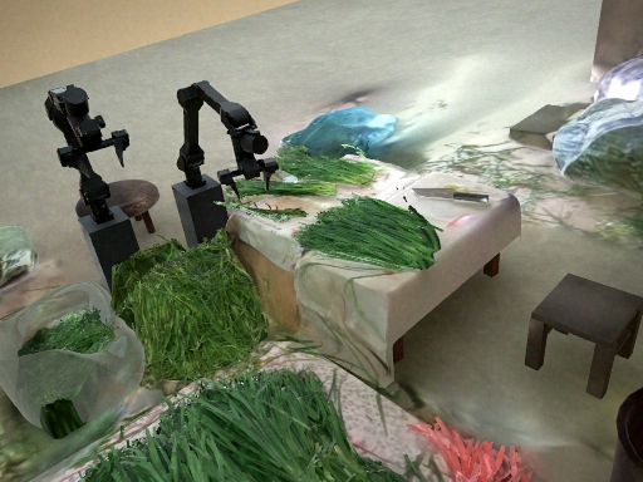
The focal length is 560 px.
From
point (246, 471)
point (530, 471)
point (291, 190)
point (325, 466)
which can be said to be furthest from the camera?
point (291, 190)

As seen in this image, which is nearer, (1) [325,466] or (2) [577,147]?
(1) [325,466]

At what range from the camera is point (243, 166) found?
165.7cm

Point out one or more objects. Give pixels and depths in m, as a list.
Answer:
- whitish covering (357, 299): 1.459 m
- green chives (67, 362): 1.395 m

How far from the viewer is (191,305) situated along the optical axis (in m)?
1.66

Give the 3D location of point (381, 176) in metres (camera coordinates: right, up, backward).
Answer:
(0.212, 0.229, -1.974)

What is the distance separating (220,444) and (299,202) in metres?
0.95

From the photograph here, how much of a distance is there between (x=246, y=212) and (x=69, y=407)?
76.2 cm

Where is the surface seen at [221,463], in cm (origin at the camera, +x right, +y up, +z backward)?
(-18.1, -40.5, -101.2)

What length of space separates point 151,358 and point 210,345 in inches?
7.48

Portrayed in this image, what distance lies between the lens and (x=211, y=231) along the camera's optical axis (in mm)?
2106

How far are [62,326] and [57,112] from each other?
0.70 meters

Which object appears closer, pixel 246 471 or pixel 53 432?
pixel 246 471

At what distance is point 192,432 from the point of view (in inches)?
42.45

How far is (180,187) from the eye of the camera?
2.07 m

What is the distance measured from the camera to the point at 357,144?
9.055 ft

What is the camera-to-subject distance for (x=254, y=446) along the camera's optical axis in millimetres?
1065

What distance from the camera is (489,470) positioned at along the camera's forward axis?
121.0cm
